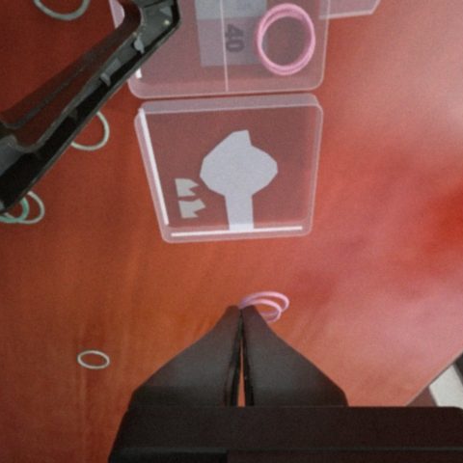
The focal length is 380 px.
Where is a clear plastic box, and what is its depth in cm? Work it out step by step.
Location: (217, 178)
Edge pixels: (145, 172), (318, 164)
Size in pixels = √((318 - 145)² + (172 - 164)²) = 173 px
Actual size ≈ 7.3 cm
Depth = focal length × actual size / size in pixels = 380 × 7.3 / 173 = 16.0 cm
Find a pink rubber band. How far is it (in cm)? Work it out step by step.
Location: (283, 7)
Edge pixels: (255, 36), (314, 36)
Size in pixels = 314 - 255 = 59 px
Actual size ≈ 2.0 cm
Depth = focal length × actual size / size in pixels = 380 × 2.0 / 59 = 12.9 cm
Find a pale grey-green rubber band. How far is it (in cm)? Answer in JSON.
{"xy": [68, 17], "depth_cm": 12.8}
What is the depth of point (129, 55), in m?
0.113
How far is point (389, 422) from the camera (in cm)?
7.0
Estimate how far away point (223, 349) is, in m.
0.102
